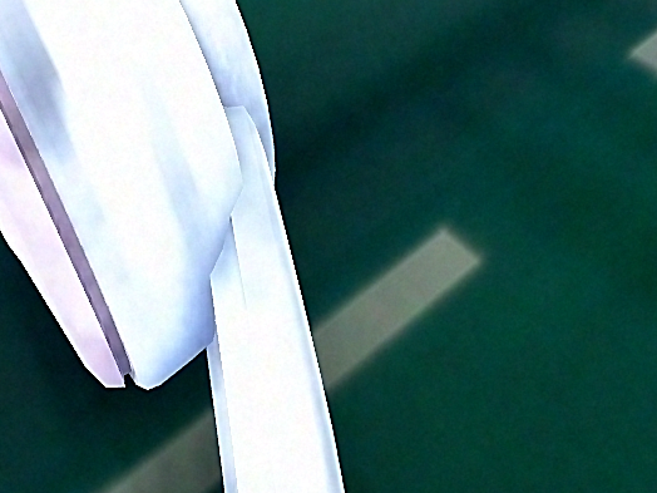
Calculate the distance from pixel (631, 440) to pixel (281, 346). (Unit: inches) No need to be exact. Don't use digits. Four inches
What distance is pixel (371, 390) from the camera at, in inches? No need to be exact. Don't use digits. Six inches
Between pixel (371, 390) and pixel (406, 121), what's the distance, in inches? No need to be exact. Don't use digits. Three inches
